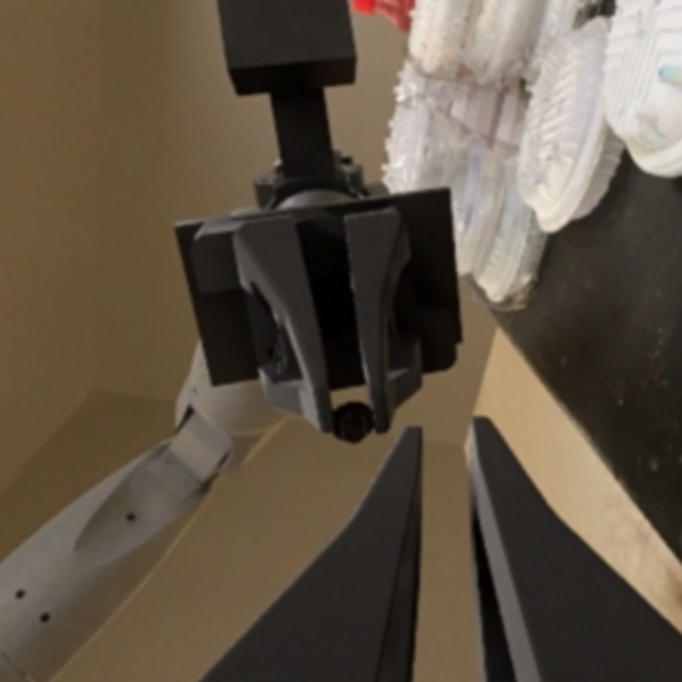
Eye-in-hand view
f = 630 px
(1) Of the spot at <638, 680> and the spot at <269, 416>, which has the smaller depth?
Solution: spot at <638, 680>
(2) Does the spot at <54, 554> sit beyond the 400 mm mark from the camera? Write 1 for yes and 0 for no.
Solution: 1
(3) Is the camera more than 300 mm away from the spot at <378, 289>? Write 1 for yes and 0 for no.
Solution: 0
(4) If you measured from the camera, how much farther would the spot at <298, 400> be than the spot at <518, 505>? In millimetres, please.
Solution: 113
